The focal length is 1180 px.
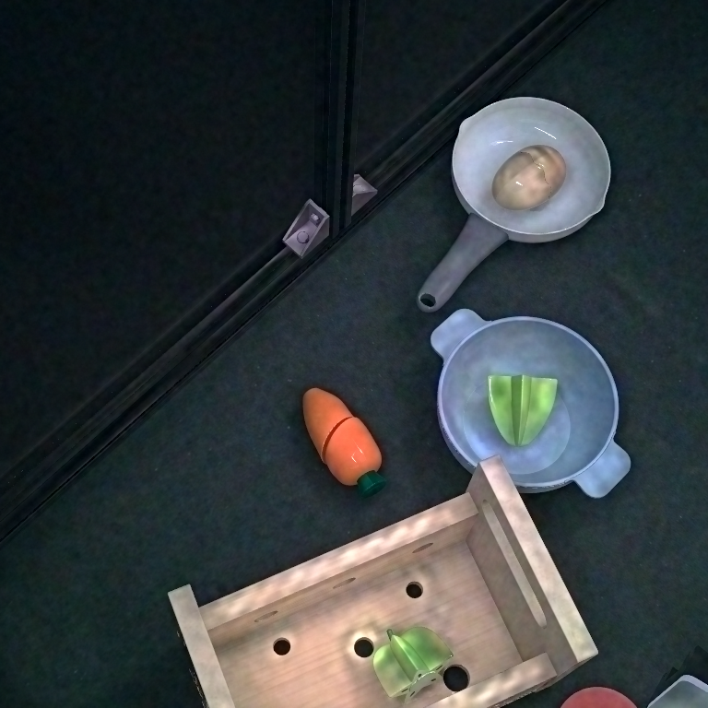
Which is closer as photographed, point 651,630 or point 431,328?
point 651,630

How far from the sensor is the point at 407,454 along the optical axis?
0.809 meters

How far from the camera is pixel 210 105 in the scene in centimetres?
63.1

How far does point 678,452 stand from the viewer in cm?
81.6

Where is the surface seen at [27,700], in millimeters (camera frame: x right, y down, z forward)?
(-205, 217, 739)

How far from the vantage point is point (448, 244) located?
0.873 meters

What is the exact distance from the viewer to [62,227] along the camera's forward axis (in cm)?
60.2

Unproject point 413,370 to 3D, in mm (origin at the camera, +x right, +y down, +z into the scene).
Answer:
(42, 11, 833)

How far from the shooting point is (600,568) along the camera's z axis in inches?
30.84

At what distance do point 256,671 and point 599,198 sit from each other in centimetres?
41.9

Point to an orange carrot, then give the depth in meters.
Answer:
(349, 438), 0.773 meters

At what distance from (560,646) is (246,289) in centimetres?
33.5

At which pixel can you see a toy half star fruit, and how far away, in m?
(524, 408), 0.783 m

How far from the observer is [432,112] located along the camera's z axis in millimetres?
912

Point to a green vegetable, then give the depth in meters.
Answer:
(416, 645), 0.722 meters

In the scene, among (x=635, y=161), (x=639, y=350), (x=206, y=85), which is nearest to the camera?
(x=206, y=85)

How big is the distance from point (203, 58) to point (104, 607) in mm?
367

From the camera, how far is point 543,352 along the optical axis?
821mm

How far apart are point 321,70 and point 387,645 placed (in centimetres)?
35.0

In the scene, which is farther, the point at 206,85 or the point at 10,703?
the point at 10,703
